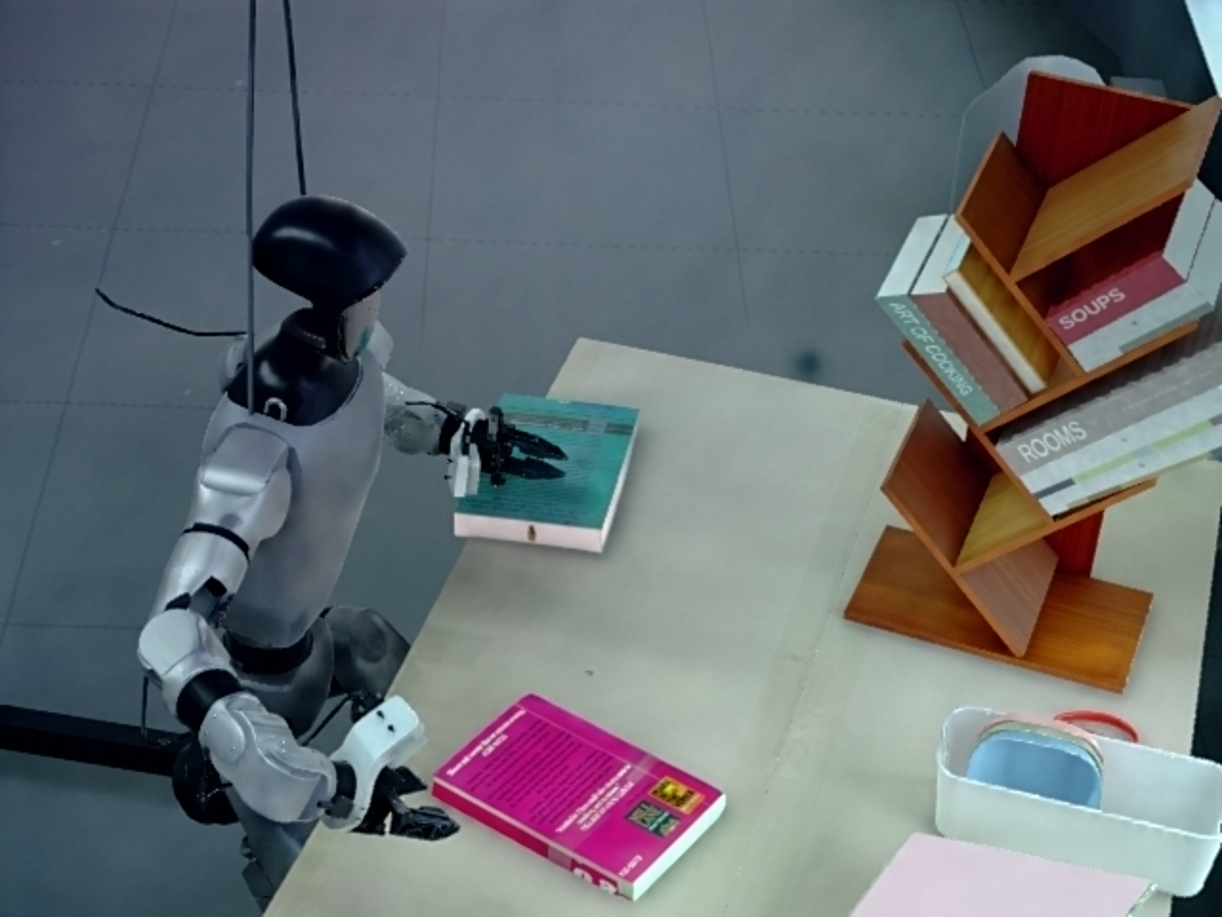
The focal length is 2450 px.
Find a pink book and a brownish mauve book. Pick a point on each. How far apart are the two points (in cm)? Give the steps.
Pink book: pixel (564, 765), depth: about 238.2 cm
Brownish mauve book: pixel (940, 295), depth: about 235.5 cm
Difference in the image plane: about 58.1 cm
Depth difference = 238.2 - 235.5 = 2.7 cm
Straight-line distance = sqrt(difference in the image plane^2 + depth difference^2) = sqrt(58.1^2 + 2.7^2) = 58.2 cm
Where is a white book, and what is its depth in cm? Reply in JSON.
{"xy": [1150, 465], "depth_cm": 238.0}
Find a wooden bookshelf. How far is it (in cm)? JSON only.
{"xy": [961, 595], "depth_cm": 265.8}
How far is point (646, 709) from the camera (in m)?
2.497
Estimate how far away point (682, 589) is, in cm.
266.2
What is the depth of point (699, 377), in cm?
300.8
